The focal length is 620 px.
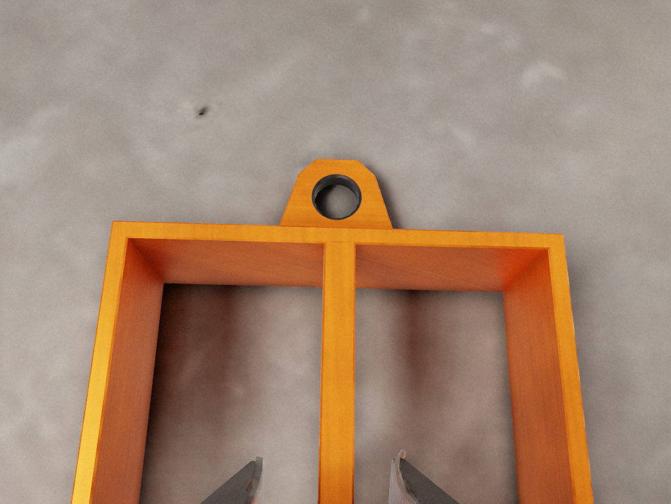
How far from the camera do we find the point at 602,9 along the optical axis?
208mm

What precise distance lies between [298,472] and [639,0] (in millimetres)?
188

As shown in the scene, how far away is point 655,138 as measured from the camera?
0.192 m

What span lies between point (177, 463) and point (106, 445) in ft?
0.108

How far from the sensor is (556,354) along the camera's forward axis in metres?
0.133

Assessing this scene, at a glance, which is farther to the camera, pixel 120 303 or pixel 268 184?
pixel 268 184

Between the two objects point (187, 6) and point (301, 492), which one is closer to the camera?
point (301, 492)

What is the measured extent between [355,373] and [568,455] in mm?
58

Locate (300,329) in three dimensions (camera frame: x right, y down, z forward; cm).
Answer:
(-1.0, 2.1, 16.8)

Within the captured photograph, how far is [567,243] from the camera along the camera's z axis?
179 millimetres

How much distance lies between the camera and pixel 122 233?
137mm

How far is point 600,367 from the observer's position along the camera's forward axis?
16.8cm

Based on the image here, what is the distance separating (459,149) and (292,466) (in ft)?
0.338

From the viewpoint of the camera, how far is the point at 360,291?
0.172 metres

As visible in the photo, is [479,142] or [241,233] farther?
[479,142]

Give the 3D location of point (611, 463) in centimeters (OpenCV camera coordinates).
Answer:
(7.1, 5.4, 16.0)

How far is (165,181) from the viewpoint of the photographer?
181 millimetres
